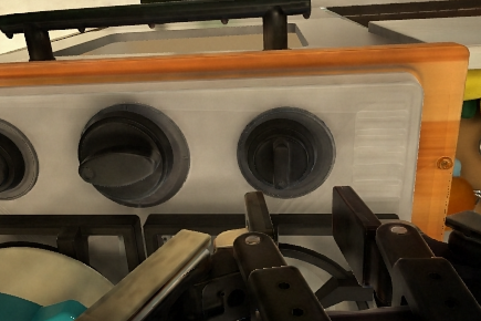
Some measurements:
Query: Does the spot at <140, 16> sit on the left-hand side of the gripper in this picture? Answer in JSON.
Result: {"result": true}
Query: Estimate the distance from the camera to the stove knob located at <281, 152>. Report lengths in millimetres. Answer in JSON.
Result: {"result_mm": 198}
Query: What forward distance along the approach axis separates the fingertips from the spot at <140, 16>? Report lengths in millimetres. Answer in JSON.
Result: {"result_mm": 132}
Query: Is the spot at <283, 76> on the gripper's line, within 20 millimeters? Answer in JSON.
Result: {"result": false}
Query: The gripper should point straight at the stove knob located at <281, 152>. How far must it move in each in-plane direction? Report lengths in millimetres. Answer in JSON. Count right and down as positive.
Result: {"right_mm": -1, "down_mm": -13}
